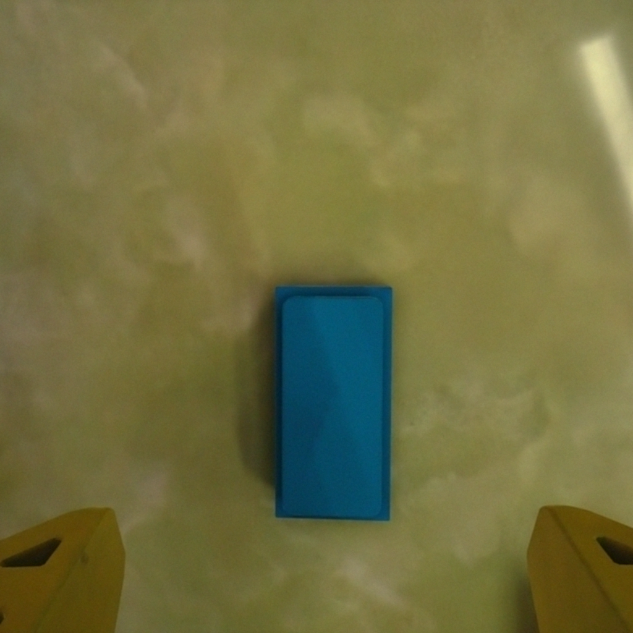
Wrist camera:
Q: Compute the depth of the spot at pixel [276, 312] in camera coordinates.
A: 19.5 cm
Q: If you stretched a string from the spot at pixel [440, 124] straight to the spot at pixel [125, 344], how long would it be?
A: 11.4 cm
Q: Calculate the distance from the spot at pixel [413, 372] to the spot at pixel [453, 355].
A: 1.3 cm
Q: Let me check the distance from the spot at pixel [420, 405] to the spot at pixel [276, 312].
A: 5.3 cm
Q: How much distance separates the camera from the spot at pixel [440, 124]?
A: 20.8 cm
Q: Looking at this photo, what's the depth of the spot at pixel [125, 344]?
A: 22.0 cm
